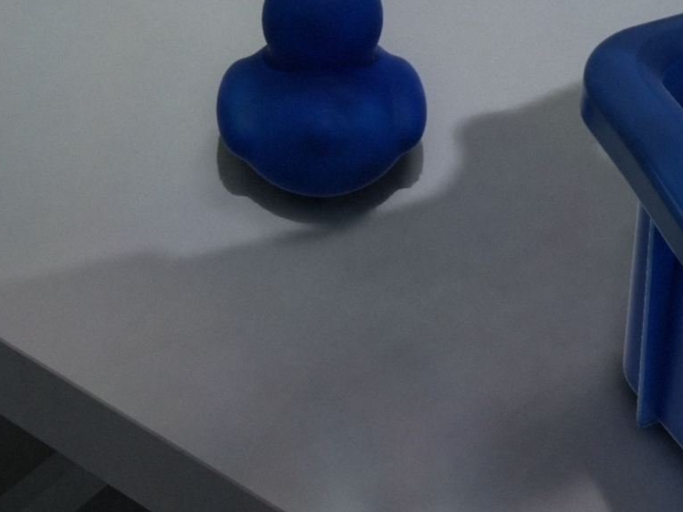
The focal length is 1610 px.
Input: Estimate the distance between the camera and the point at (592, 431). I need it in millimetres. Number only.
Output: 303
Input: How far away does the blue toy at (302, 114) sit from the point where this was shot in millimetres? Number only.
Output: 344
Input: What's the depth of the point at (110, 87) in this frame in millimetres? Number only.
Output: 395
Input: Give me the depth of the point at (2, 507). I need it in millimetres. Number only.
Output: 1054
